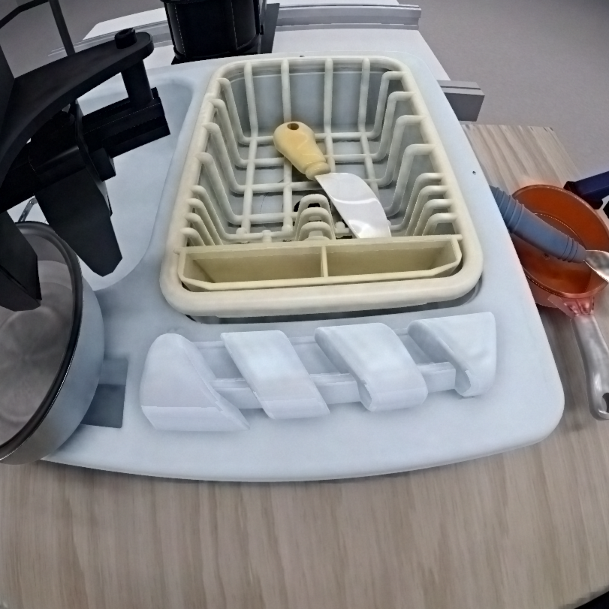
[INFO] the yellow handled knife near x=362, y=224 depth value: 20 centimetres
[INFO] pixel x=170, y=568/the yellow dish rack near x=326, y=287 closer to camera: the yellow dish rack near x=326, y=287
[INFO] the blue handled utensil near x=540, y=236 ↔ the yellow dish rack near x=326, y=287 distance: 16 centimetres
